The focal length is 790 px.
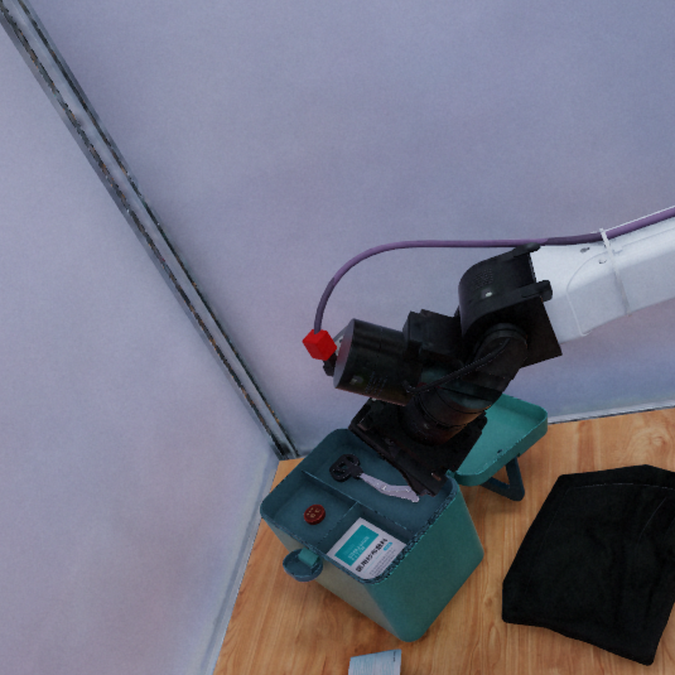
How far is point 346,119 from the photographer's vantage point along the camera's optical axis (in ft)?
2.910

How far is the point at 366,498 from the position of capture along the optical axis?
0.927 meters

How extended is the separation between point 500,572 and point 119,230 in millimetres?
618

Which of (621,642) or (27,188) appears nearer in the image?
(621,642)

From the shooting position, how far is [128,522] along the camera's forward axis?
2.968 feet

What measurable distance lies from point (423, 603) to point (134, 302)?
50.2cm

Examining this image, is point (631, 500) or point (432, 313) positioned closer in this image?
point (432, 313)

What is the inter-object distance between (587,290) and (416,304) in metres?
0.509

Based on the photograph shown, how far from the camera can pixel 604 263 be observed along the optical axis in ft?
1.724

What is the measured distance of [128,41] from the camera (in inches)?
34.72

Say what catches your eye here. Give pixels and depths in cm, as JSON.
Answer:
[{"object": "green medicine kit box", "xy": [439, 577], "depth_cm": 86.1}, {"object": "folded black cloth", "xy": [620, 582], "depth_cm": 80.7}]

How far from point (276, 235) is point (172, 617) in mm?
485

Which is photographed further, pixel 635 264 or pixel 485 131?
pixel 485 131

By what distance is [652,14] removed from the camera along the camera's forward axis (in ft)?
2.462

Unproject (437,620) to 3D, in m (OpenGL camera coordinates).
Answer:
(0.115, -0.323, -0.881)

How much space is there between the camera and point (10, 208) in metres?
0.833

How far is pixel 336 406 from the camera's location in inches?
46.94

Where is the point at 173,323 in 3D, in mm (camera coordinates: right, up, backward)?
(-215, 17, -1060)
